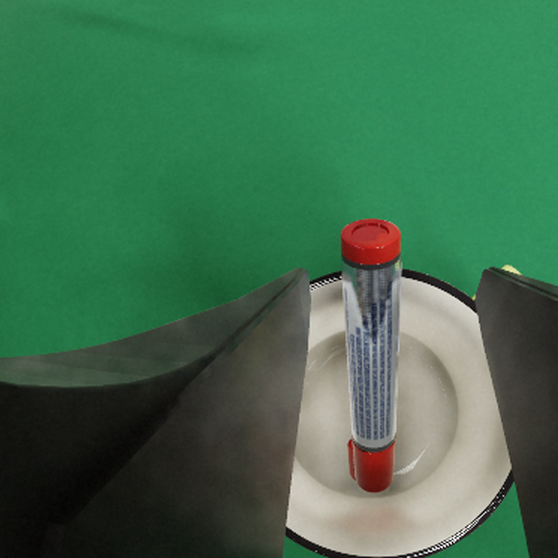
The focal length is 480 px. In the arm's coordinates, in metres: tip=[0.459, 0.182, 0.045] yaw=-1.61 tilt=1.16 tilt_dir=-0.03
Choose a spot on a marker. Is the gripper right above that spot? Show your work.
Marker: at (365, 274)
Where the gripper would land: (386, 310)
Offset right in the picture ≈ -0.006 m
Offset up in the picture ≈ 0.008 m
Picture right, in the arm's axes = (cos(yaw), sin(yaw)) = (cos(-1.61), sin(-1.61)) = (-0.039, -0.999)
Picture up, in the arm's axes = (-sin(yaw), cos(yaw)) = (0.999, -0.039)
Move = offset right × picture right + offset up × picture up = -0.006 × (-0.039, -0.999) + 0.008 × (0.999, -0.039) = (0.008, 0.006) m
Target = tip + move = (0.459, 0.182) + (0.008, 0.006) = (0.467, 0.188) m
Distance to move = √(0.008² + 0.006²) = 0.010 m
Lined up (within 0.02 m)? 0.010 < 0.02, so yes
